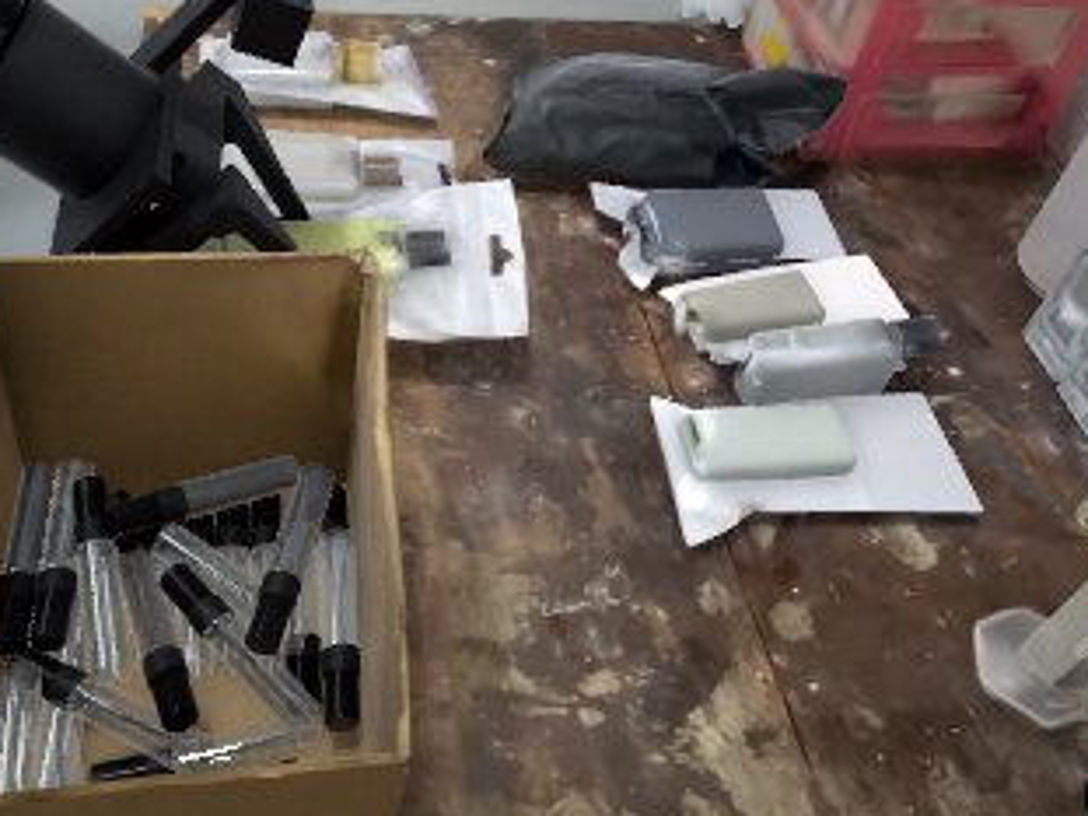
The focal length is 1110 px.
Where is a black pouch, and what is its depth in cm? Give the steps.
Location: (715, 117)
Edges: (503, 122), (824, 122)
Span in pixels = 824 - 503 = 321 px
Real span ≈ 17.0 cm
Depth = focal length * real span / span in pixels = 1110 * 17.0 / 321 = 58.8 cm
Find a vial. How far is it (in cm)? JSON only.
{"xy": [145, 509], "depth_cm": 39.1}
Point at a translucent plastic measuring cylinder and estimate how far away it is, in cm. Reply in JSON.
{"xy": [1016, 674], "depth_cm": 42.9}
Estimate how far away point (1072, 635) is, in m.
0.403
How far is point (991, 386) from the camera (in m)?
0.541
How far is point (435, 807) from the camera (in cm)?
37.4
